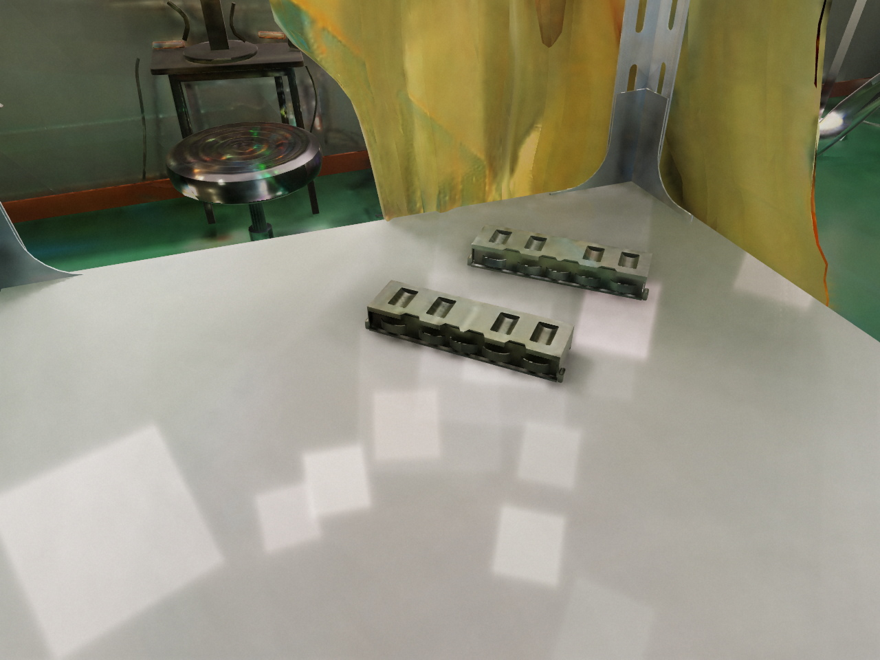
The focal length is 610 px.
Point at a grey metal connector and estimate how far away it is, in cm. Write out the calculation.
Pixel: (468, 324)
Edge pixels: (369, 304), (567, 353)
Size in pixels = sqrt((567 - 369)^2 + (353 - 304)^2) = 204 px
Actual size: about 11.6 cm
Distance = focal length * actual size / size in pixels = 610 * 11.6 / 204 = 34.7 cm
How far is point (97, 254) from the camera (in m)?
1.75
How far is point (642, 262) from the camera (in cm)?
39.1
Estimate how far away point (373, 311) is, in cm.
35.5
